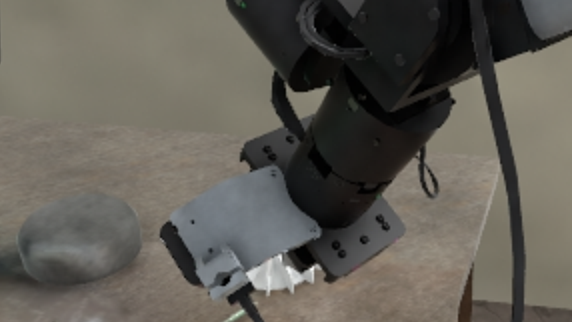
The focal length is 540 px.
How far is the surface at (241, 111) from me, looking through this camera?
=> The photo places the surface at (241, 111) at a depth of 172.2 cm.
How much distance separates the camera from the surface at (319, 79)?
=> The surface at (319, 79) is at a depth of 28.8 cm.
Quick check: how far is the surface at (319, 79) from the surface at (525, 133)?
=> The direct distance between the surface at (319, 79) and the surface at (525, 133) works out to 147.0 cm.
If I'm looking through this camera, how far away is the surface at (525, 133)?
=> The estimated depth of the surface at (525, 133) from the camera is 157.9 cm.
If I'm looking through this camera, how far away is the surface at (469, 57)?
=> The estimated depth of the surface at (469, 57) from the camera is 19.4 cm.
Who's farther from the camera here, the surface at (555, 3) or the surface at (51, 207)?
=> Out of the surface at (555, 3) and the surface at (51, 207), the one further from the camera is the surface at (51, 207).
